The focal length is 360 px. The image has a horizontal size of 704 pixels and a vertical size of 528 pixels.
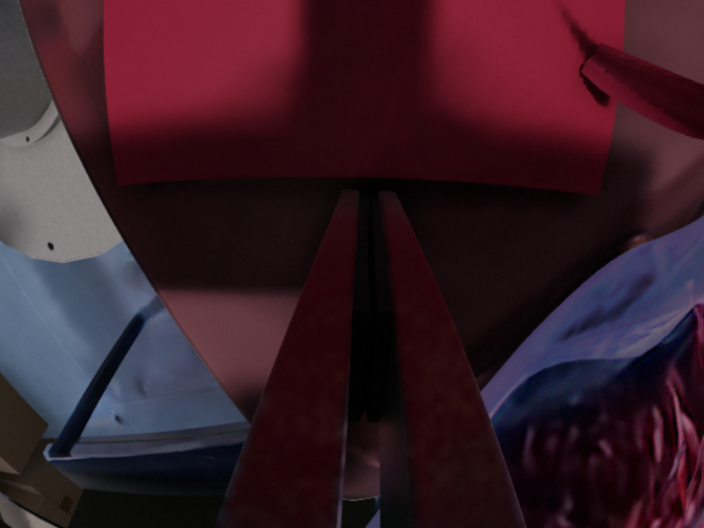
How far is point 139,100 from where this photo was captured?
0.070m

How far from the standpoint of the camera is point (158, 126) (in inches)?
2.88

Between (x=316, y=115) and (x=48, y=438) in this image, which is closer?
(x=316, y=115)

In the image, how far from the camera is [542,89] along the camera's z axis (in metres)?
0.072

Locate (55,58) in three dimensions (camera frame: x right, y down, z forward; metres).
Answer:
(-0.083, -0.058, 0.065)

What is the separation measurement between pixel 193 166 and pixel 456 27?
0.069m

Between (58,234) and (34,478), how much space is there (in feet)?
4.494

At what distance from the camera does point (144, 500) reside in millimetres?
373

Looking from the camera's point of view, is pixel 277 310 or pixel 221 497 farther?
pixel 221 497

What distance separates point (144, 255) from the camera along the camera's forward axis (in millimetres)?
95

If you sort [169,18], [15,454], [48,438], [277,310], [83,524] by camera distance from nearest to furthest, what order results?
[169,18] < [277,310] < [83,524] < [15,454] < [48,438]

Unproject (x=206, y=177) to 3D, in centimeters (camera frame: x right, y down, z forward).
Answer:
(-3.5, -2.1, 8.0)

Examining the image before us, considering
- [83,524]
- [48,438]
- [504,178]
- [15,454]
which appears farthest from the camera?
[48,438]

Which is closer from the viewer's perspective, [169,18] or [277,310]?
[169,18]

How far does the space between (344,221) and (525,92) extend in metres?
0.054

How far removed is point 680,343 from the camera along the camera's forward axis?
0.286 feet

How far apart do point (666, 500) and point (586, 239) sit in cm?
8.8

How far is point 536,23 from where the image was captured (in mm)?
64

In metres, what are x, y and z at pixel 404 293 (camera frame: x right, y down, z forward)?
(0.007, 0.004, 0.046)

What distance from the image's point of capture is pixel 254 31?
65 millimetres

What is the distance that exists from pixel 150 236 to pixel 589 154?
0.124 meters

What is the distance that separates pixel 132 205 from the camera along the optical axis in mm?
88
